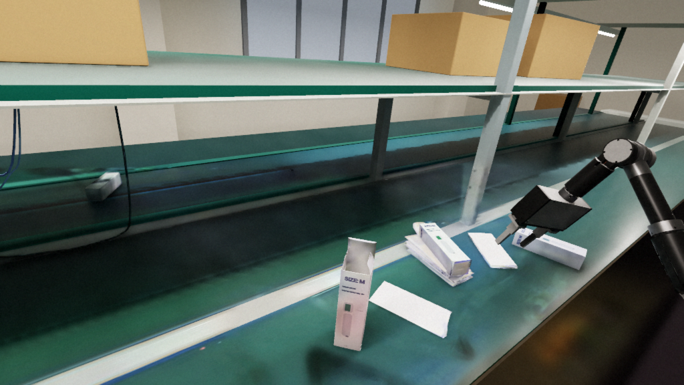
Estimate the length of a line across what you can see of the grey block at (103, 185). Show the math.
True size ≈ 13.8 cm
Edge pixels: (87, 198), (120, 174)
Apparent size = sqrt((120 - 87)^2 + (198 - 174)^2) = 41 px
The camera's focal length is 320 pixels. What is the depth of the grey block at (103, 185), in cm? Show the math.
Depth = focal length * true size / apparent size = 320 * 13.8 / 41 = 107.7 cm
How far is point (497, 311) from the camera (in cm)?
71.1
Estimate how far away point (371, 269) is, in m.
0.530
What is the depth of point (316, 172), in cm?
136.4
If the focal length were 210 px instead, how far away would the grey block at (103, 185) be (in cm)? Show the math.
Depth = focal length * true size / apparent size = 210 * 13.8 / 41 = 70.7 cm
